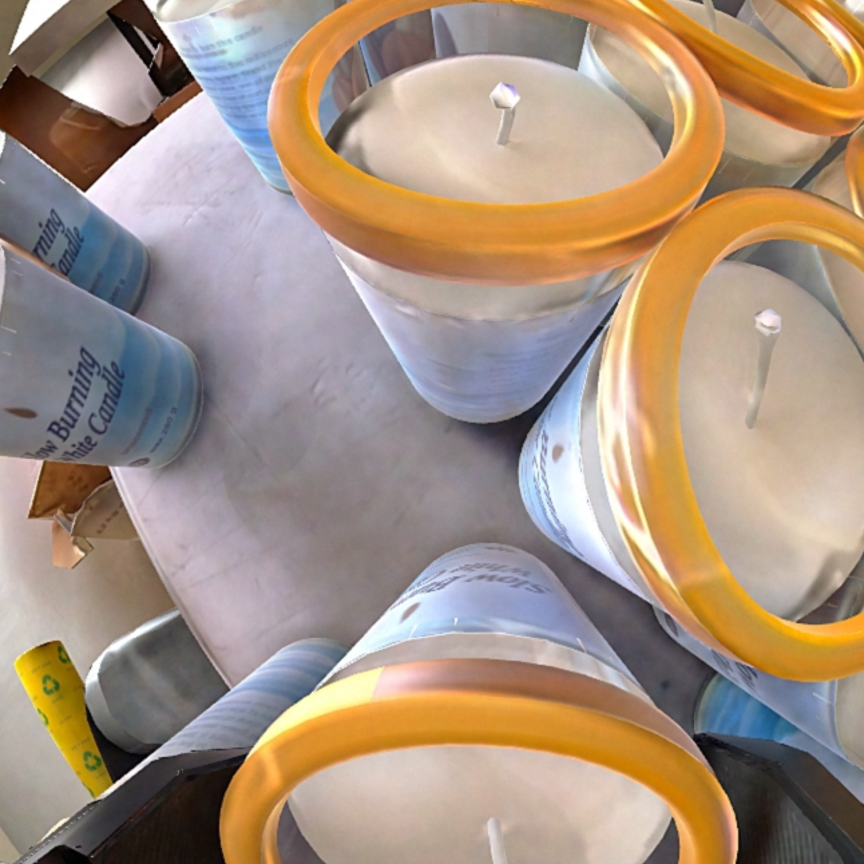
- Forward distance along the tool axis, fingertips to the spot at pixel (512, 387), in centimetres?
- Around 4.6 cm to go.
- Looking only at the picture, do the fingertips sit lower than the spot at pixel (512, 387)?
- Yes.
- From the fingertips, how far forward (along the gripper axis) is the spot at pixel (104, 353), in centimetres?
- Roughly 4.2 cm ahead of the tips.
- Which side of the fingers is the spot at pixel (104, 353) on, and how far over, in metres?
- 0.133 m to the left to line up with the spot at pixel (104, 353).
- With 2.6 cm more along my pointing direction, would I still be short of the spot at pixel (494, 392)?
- yes
